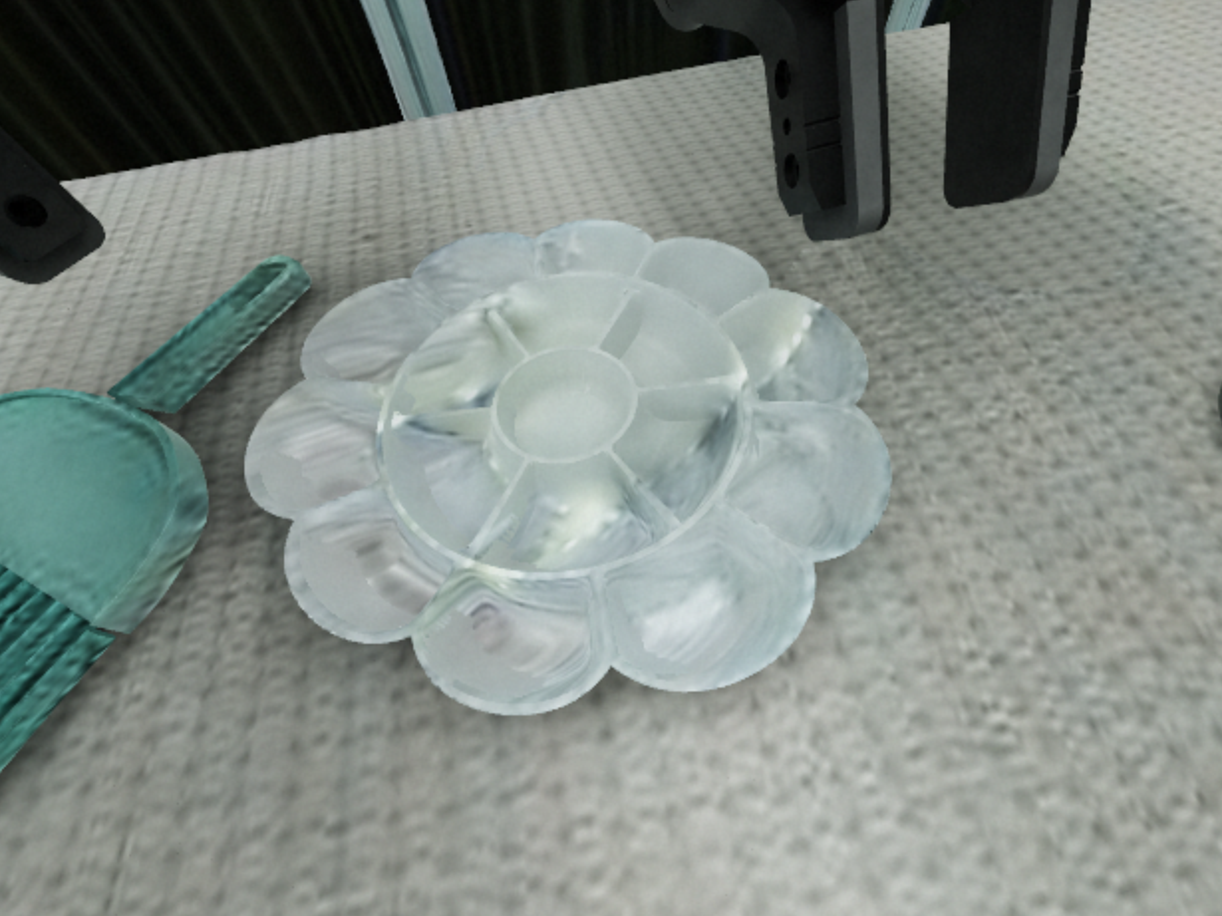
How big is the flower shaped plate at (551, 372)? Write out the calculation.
True size ~ 15.8 cm
Edges: (262, 507), (873, 423)
Size in the image = sqrt((873 - 262)**2 + (507 - 423)**2) = 617 px
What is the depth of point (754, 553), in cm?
11.6
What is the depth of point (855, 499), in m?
0.12
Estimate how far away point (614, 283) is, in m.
0.17
